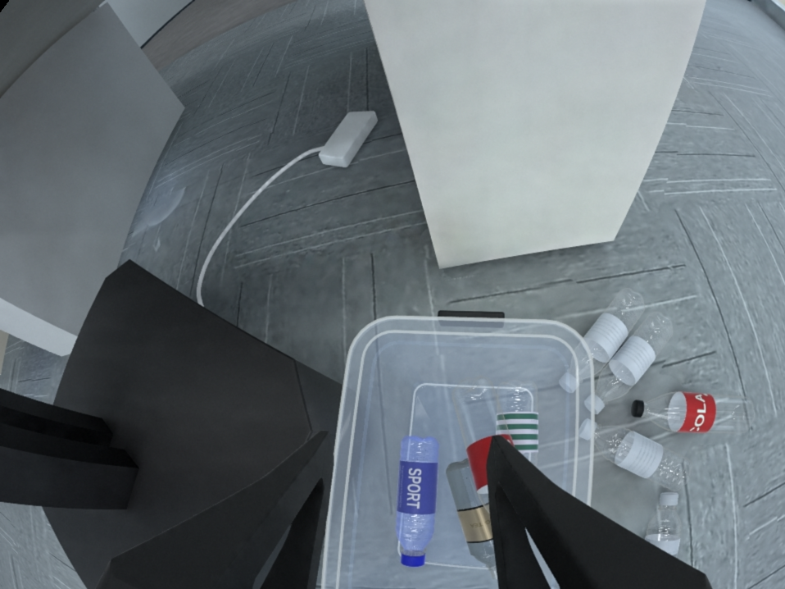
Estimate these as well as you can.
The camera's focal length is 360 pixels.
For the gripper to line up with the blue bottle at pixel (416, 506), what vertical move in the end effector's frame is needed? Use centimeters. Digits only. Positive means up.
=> -36.4
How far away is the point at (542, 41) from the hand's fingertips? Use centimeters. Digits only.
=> 34.9
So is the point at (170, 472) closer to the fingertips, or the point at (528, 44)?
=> point at (528, 44)
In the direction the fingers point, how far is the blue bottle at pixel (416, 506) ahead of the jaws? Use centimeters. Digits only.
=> 23.4
